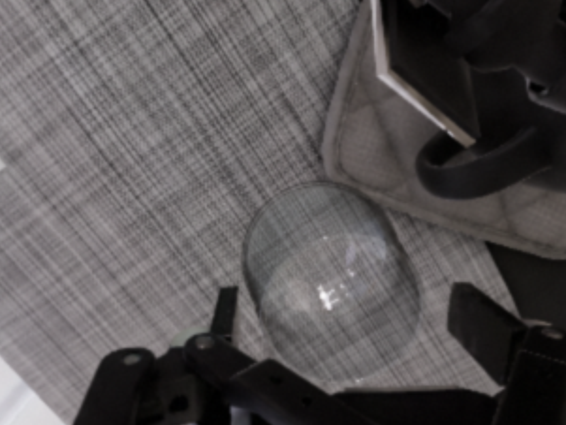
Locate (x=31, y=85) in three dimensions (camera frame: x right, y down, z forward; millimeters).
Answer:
(-151, -75, 238)

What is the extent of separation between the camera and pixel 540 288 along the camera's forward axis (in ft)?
0.947

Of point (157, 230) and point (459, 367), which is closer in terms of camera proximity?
point (157, 230)

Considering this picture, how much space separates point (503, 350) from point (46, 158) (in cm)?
26.3

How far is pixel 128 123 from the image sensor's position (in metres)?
0.246

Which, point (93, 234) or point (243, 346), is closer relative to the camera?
point (93, 234)

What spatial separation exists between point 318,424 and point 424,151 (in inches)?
6.74

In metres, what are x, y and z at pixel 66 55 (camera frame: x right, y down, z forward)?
(-0.128, -0.092, 0.236)

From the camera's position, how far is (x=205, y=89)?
0.803 feet

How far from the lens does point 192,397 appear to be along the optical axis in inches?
4.11

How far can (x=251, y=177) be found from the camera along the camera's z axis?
258mm

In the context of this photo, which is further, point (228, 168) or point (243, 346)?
point (243, 346)

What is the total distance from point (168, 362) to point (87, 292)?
0.191 meters

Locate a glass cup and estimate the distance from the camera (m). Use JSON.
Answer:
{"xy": [343, 275], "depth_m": 0.260}

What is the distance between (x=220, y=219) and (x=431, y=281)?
15.3cm

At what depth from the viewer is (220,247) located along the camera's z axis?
267 mm

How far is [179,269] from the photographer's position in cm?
26.9

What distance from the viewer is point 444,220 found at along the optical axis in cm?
26.2
